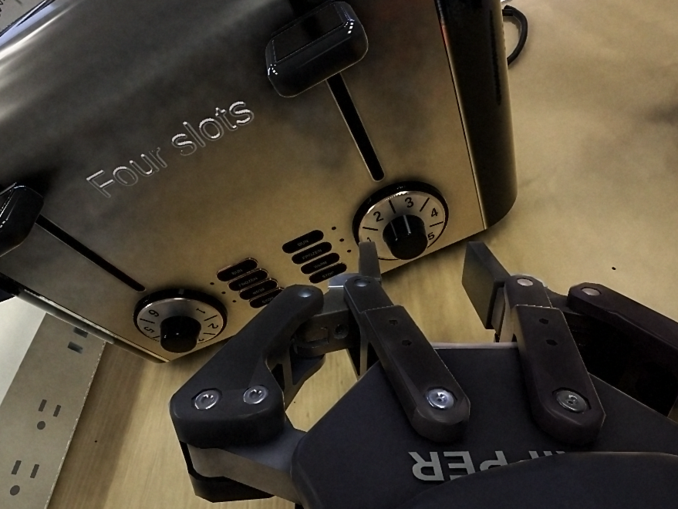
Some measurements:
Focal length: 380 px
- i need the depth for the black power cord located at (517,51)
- about 32.2 centimeters
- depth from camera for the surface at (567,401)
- about 7.3 centimeters
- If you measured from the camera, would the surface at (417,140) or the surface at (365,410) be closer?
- the surface at (365,410)
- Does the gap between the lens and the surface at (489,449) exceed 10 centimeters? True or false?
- false
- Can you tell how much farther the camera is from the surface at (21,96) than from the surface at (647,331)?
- about 4.5 centimeters
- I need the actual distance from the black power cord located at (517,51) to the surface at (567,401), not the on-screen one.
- about 33.5 centimeters
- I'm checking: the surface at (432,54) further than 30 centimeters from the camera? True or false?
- false
